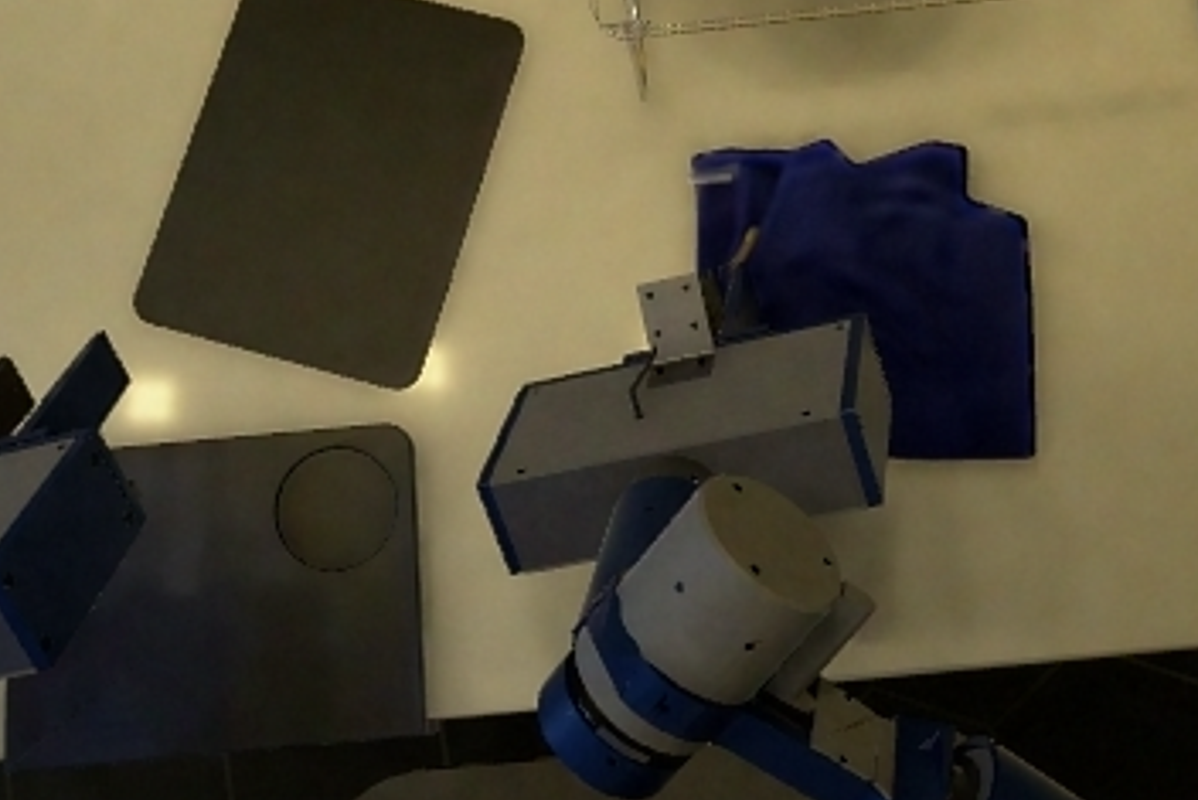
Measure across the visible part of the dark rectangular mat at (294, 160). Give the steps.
Actual size ≈ 14.9 cm
Edge pixels: (194, 129), (469, 216)
Size in the image = √((469 - 194)² + (216 - 129)²) = 288 px
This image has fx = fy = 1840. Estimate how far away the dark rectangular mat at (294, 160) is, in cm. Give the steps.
Depth = focal length × actual size / size in the image = 1840 × 14.9 / 288 = 95.2 cm
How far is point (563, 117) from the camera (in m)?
0.943
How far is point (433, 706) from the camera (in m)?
0.868
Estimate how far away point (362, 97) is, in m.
0.943
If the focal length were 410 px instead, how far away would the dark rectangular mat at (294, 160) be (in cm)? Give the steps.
Depth = focal length × actual size / size in the image = 410 × 14.9 / 288 = 21.2 cm
